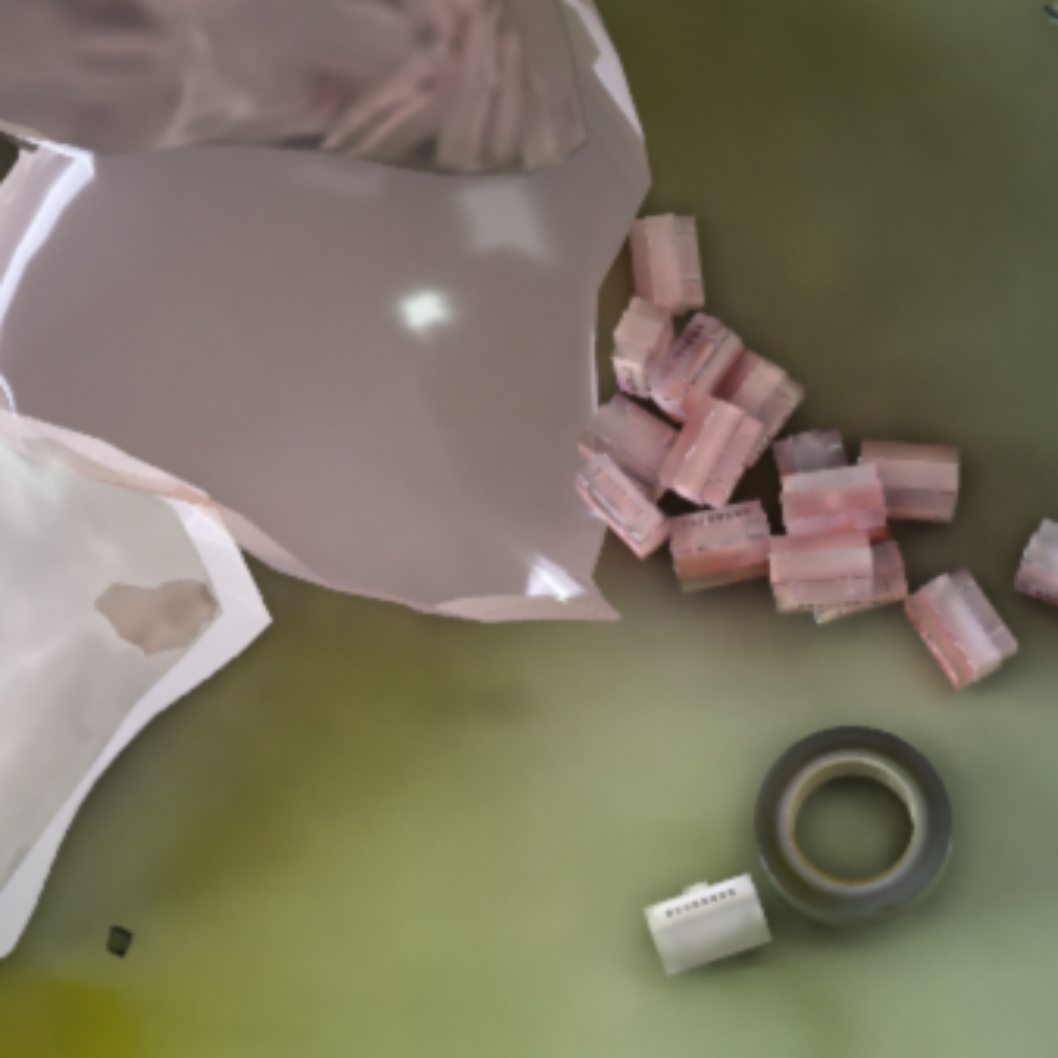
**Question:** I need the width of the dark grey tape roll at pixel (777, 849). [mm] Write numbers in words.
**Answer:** fifty-eight millimetres

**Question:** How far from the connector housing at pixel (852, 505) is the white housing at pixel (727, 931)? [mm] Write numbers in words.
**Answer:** one hundred thirty-seven millimetres

